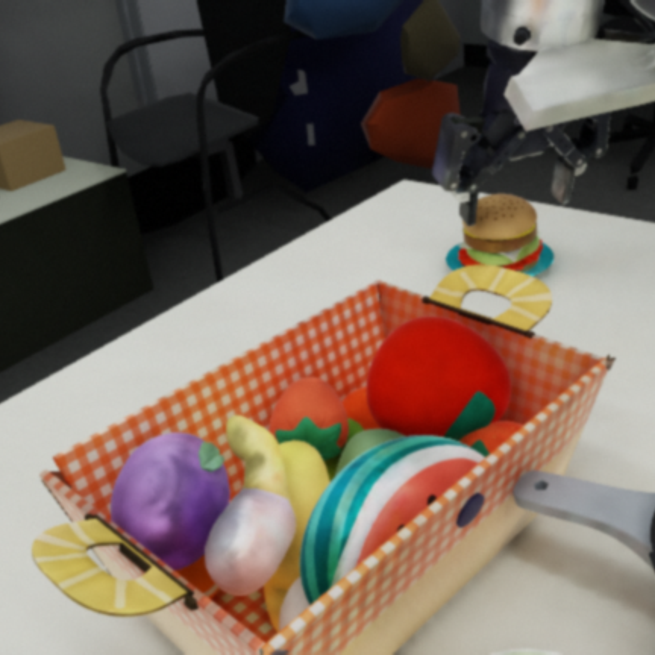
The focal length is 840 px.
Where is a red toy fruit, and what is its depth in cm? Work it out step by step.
Location: (414, 393)
Edge pixels: (368, 371), (510, 384)
Size in pixels = sqrt((510 - 368)^2 + (384 - 371)^2) = 143 px
Actual size: about 8.2 cm
Distance from the camera = focal length * actual size / size in pixels = 840 * 8.2 / 143 = 48.2 cm
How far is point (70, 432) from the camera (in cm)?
63.2
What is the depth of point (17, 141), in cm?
237.0
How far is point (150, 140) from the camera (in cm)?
240.2
